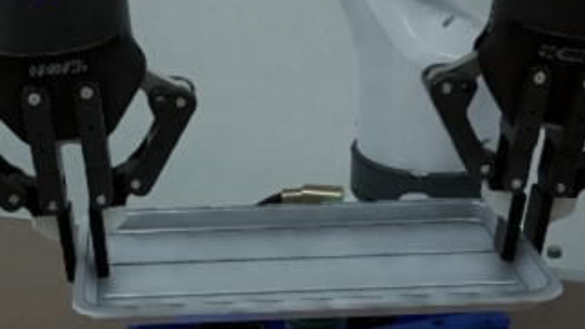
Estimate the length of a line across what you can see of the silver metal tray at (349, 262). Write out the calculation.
Physical size ≈ 23.6 cm
Opposite edges: (74, 269), (537, 251)
Size in the image = √((537 − 74)² + (269 − 251)²) = 463 px
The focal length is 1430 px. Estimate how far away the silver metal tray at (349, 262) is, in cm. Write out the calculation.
Distance from the camera = focal length × physical size / size in the image = 1430 × 23.6 / 463 = 72.9 cm
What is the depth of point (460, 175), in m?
1.01
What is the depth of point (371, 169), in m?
1.03
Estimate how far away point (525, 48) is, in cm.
70.4
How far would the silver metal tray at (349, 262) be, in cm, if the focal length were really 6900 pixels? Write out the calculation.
Distance from the camera = focal length × physical size / size in the image = 6900 × 23.6 / 463 = 351.7 cm
